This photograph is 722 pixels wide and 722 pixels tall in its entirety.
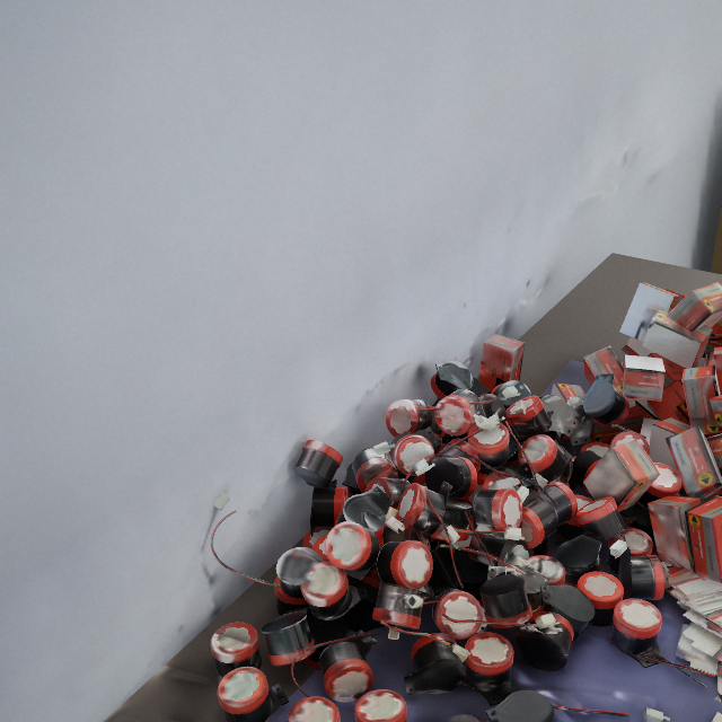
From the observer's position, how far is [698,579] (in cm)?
114.4

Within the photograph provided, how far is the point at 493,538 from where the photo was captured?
1132mm

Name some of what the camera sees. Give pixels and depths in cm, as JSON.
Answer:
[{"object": "buzzer", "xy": [636, 635], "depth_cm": 106.2}]

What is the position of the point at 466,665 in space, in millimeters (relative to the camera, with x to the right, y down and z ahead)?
(113, 327, 1044)

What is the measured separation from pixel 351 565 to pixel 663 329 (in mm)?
626

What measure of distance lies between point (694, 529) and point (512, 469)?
0.747ft

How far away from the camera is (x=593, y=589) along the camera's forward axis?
1.117 m

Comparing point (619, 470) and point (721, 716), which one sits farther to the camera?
point (619, 470)

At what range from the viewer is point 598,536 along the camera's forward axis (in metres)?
1.184

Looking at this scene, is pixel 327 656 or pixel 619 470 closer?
pixel 327 656

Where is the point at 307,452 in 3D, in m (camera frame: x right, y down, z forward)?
(-0.066, 0.113, 1.195)

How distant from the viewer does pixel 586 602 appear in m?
1.097

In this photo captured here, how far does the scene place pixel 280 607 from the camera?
1141 mm

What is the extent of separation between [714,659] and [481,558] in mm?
274

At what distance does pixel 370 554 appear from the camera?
1070 millimetres

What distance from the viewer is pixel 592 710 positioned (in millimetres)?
1005

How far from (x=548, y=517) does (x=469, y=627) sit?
0.183 metres

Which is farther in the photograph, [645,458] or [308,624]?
[645,458]
